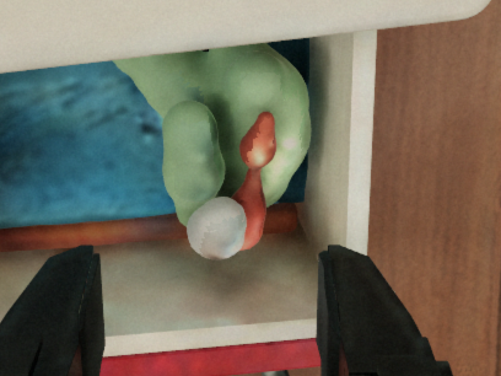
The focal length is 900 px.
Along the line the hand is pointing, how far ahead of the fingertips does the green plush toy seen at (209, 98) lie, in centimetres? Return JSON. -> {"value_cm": 3.1}
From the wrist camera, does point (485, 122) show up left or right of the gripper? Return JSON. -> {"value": "right"}
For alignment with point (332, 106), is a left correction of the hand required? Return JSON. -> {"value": false}
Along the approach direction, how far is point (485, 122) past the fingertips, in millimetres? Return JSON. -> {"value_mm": 113}
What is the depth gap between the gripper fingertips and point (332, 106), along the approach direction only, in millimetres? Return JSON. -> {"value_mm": 36}
